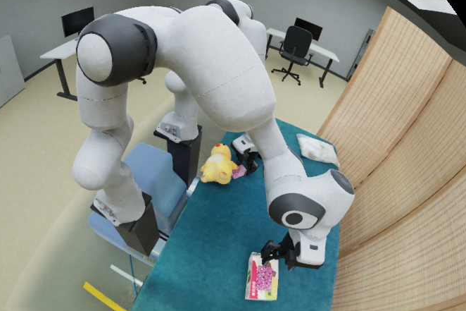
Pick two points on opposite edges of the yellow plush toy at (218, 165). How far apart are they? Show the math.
Actual size ≈ 11.9 cm
Endpoints: (207, 159), (232, 173)
Size in pixels = √((232 - 207)² + (173 - 159)²) = 29 px
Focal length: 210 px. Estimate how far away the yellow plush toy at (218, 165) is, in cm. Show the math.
Depth = focal length · actual size / size in pixels = 210 · 11.9 / 29 = 86.2 cm
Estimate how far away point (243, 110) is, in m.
0.24
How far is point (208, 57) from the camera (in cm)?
20.4
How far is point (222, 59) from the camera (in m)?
0.20
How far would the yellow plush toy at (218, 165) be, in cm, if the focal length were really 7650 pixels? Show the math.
Depth = focal length · actual size / size in pixels = 7650 · 11.9 / 29 = 3139.1 cm
